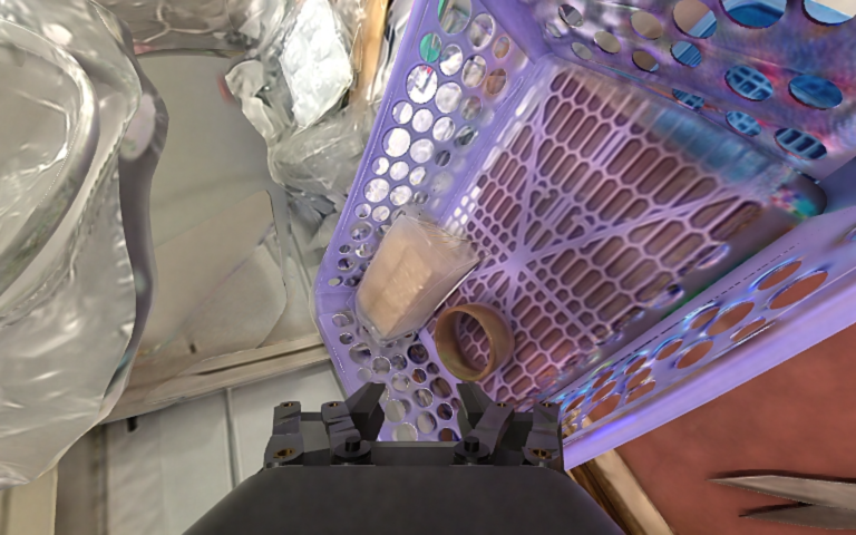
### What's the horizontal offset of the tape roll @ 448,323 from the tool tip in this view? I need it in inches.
right: 1.2 in

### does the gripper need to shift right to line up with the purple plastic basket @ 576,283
yes

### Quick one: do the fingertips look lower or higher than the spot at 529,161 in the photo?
lower

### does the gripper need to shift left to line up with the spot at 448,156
no

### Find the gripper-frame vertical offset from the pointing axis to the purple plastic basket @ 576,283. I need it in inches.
up: 3.3 in

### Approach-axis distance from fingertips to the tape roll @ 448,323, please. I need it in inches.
6.9 in

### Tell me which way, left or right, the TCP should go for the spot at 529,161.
right

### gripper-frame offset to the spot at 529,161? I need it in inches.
right: 4.5 in, up: 8.5 in and forward: 3.8 in

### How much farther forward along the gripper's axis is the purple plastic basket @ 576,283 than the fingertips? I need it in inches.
3.4 in

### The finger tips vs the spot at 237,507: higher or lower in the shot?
higher

